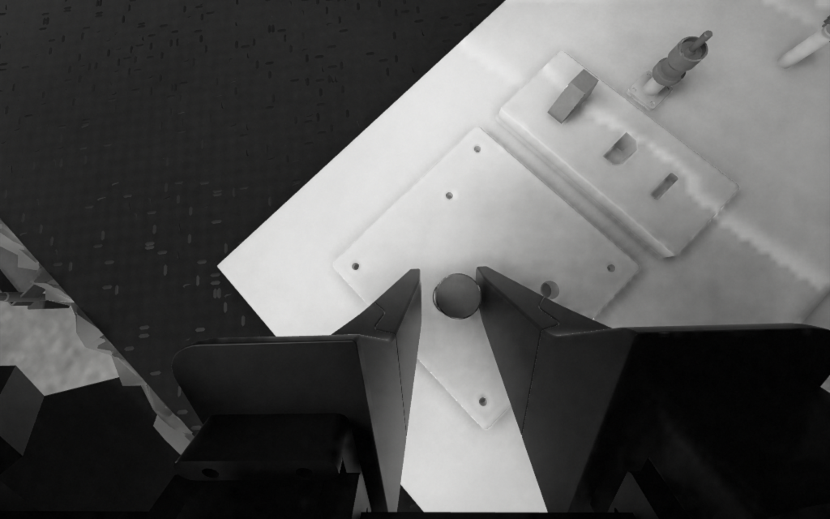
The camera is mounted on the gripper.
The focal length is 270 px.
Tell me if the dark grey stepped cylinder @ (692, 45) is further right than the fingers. Yes.
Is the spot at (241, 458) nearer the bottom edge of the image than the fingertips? Yes.
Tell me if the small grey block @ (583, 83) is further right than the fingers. Yes.
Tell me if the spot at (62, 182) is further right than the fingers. No.
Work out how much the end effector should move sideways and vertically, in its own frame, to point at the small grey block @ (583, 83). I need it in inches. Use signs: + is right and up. [2.6, 3.0]
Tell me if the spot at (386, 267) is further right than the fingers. No.
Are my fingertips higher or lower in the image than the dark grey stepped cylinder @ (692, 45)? Lower.
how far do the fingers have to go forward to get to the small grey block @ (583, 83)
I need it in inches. 2.3
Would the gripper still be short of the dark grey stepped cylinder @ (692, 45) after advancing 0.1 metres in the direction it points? No.
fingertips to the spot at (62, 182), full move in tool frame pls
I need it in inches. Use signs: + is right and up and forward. [-9.4, 1.0, 2.9]
